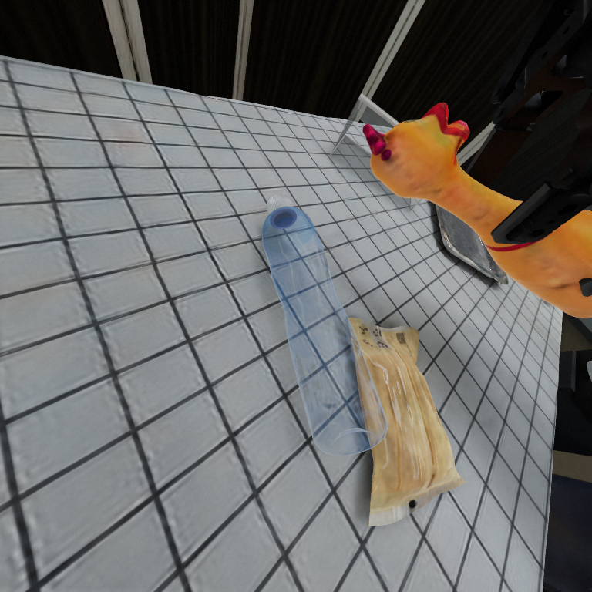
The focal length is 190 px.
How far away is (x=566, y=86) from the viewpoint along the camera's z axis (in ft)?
0.359

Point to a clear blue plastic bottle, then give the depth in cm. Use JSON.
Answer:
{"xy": [341, 375], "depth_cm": 12.8}

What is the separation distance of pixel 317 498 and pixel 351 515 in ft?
0.101

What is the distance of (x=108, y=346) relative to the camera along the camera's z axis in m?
0.132

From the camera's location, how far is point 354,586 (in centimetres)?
12.9

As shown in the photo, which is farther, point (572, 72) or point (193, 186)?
point (193, 186)

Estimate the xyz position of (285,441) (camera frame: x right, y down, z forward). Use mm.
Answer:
(-8, 112, 148)

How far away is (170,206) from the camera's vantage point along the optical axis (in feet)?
0.640

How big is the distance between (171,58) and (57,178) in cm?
65.3

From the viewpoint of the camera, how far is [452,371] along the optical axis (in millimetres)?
251

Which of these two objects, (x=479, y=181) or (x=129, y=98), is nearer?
(x=479, y=181)

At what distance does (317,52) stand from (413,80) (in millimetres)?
397

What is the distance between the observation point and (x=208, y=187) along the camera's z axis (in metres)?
0.224

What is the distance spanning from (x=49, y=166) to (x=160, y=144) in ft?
0.338

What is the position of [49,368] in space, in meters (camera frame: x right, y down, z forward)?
(-0.150, 0.044, 0.117)

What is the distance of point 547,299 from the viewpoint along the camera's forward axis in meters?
0.175

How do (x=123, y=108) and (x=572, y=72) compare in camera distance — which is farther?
(x=123, y=108)

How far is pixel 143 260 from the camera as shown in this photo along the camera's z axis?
16.4cm
